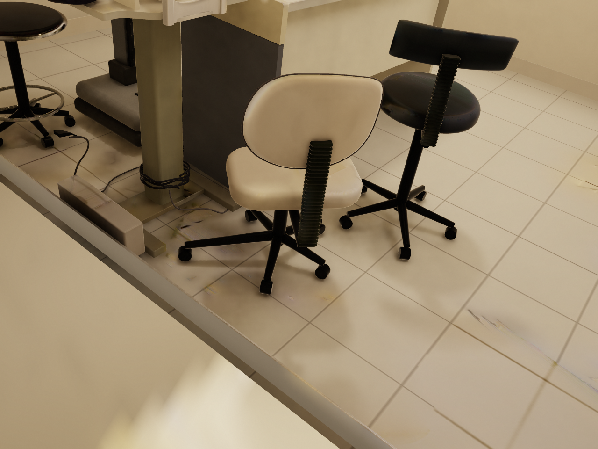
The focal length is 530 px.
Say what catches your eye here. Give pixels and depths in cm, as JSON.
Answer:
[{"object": "black stool", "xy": [40, 23], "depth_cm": 212.2}, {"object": "black chair", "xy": [423, 105], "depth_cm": 180.7}, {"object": "cream chair", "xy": [295, 152], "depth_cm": 135.9}]

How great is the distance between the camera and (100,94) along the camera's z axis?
2.444m

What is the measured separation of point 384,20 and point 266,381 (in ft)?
5.264

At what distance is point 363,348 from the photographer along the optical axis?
1.697 meters

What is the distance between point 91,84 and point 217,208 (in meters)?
0.922

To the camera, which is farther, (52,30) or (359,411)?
(52,30)

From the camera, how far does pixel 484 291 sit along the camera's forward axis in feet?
6.488

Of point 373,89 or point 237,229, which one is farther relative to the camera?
point 237,229

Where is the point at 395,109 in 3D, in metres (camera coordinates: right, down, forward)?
(0.325, -0.388, 1.810)

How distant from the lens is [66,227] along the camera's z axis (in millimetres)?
1980

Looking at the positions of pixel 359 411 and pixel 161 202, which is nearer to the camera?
pixel 359 411

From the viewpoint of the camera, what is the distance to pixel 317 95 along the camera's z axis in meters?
1.242

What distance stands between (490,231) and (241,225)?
105.8 cm

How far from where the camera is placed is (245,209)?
2196 mm

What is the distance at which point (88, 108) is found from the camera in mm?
2513

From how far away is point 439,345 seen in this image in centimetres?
174.3

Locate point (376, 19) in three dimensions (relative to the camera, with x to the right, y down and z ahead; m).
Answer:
(0.326, -0.865, 2.257)

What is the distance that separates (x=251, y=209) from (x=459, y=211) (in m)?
1.170
